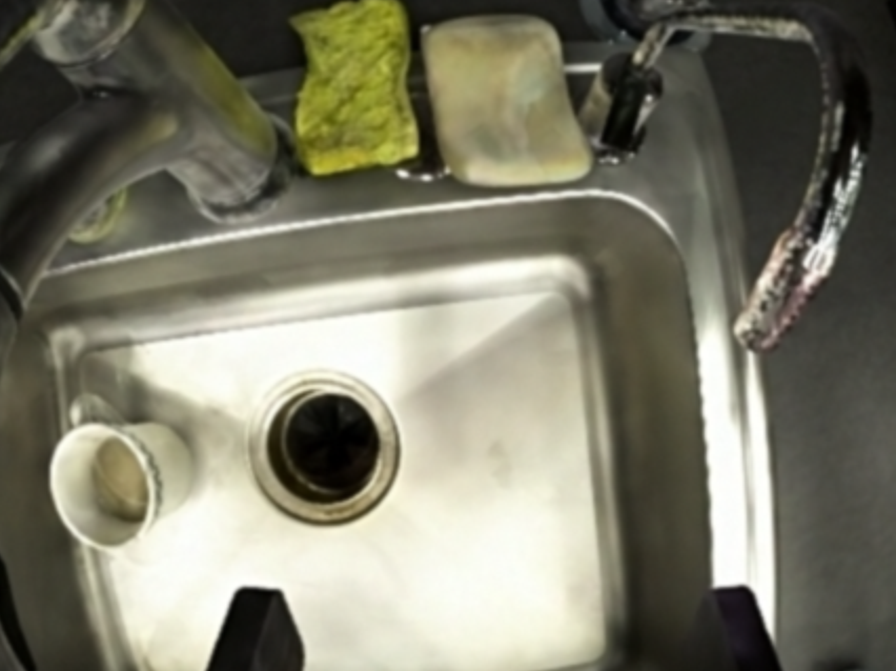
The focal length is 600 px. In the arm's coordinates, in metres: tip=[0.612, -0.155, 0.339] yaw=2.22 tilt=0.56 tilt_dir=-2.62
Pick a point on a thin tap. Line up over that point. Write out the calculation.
Thin tap: at (838, 154)
Going straight down, the gripper lands at: (456, 425)
Error right in the picture: about 0.055 m
Error up in the picture: about 0.072 m
Picture right, in the arm's axes = (cos(yaw), sin(yaw)) = (cos(2.22), sin(2.22)) = (-0.605, 0.797)
Picture up, in the arm's axes = (-sin(yaw), cos(yaw)) = (-0.797, -0.605)
Move = error right * picture right + error up * picture up = 0.055 * (-0.605, 0.797) + 0.072 * (-0.797, -0.605) = (-0.091, 0.000) m
Goal = tip + move = (0.612, -0.155) + (-0.091, 0.000) = (0.521, -0.155) m
Length of the move = sqrt((-0.091)^2 + 0.000^2) = 0.091 m
Lined up already (within 0.02 m)? 0.091 >= 0.02, so no
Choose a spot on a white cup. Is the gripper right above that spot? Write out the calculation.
White cup: at (116, 465)
Going straight down, the gripper lands at: (456, 425)
Error right in the picture: about -0.245 m
Error up in the picture: about -0.029 m
Picture right, in the arm's axes = (cos(yaw), sin(yaw)) = (cos(2.22), sin(2.22)) = (-0.605, 0.797)
Picture up, in the arm's axes = (-sin(yaw), cos(yaw)) = (-0.797, -0.605)
Move = error right * picture right + error up * picture up = -0.245 * (-0.605, 0.797) + (-0.029) * (-0.797, -0.605) = (0.171, -0.178) m
Goal = tip + move = (0.612, -0.155) + (0.171, -0.178) = (0.783, -0.333) m
Length of the move = sqrt(0.171^2 + (-0.178)^2) = 0.247 m
Lined up (within 0.02 m)? 0.247 >= 0.02, so no
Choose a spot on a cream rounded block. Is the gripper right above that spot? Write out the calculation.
Cream rounded block: at (478, 74)
Going straight down, the gripper lands at: (456, 425)
Error right in the picture: about 0.008 m
Error up in the picture: about 0.186 m
Picture right, in the arm's axes = (cos(yaw), sin(yaw)) = (cos(2.22), sin(2.22)) = (-0.605, 0.797)
Picture up, in the arm's axes = (-sin(yaw), cos(yaw)) = (-0.797, -0.605)
Move = error right * picture right + error up * picture up = 0.008 * (-0.605, 0.797) + 0.186 * (-0.797, -0.605) = (-0.153, -0.106) m
Goal = tip + move = (0.612, -0.155) + (-0.153, -0.106) = (0.459, -0.261) m
Length of the move = sqrt((-0.153)^2 + (-0.106)^2) = 0.186 m
Lined up (within 0.02 m)? 0.186 >= 0.02, so no
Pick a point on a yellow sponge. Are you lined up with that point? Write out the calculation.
Yellow sponge: at (362, 51)
Going straight down, the gripper lands at: (456, 425)
Error right in the picture: about -0.053 m
Error up in the picture: about 0.207 m
Picture right, in the arm's axes = (cos(yaw), sin(yaw)) = (cos(2.22), sin(2.22)) = (-0.605, 0.797)
Picture up, in the arm's axes = (-sin(yaw), cos(yaw)) = (-0.797, -0.605)
Move = error right * picture right + error up * picture up = -0.053 * (-0.605, 0.797) + 0.207 * (-0.797, -0.605) = (-0.133, -0.167) m
Goal = tip + move = (0.612, -0.155) + (-0.133, -0.167) = (0.479, -0.322) m
Length of the move = sqrt((-0.133)^2 + (-0.167)^2) = 0.213 m
Lined up (within 0.02 m)? 0.213 >= 0.02, so no
